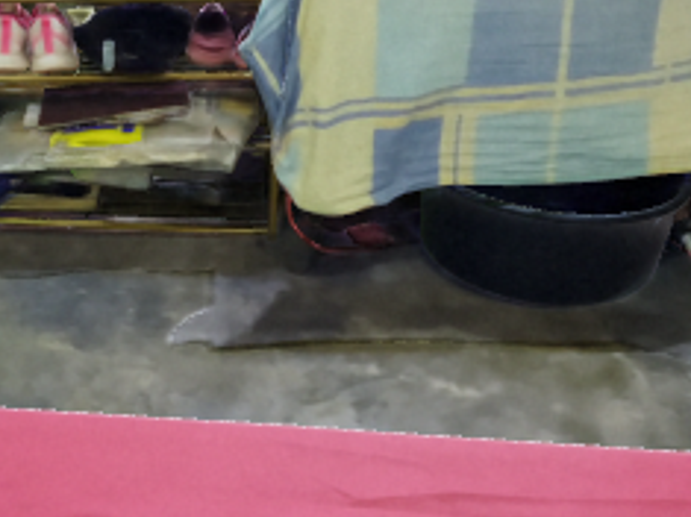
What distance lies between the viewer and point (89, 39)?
5.895 feet

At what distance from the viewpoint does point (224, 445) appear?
0.38 m

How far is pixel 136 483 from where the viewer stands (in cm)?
35.9

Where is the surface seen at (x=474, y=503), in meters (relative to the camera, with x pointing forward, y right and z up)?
(0.358, 0.046, -0.090)

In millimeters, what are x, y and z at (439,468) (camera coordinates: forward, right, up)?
(373, 35, -81)

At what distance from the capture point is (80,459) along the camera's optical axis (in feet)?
1.21

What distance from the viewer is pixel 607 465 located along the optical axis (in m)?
0.38

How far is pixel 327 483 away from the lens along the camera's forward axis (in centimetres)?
36.4

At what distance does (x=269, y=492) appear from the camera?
35.8cm

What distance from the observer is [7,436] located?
14.89 inches

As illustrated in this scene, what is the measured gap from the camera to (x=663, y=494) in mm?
367
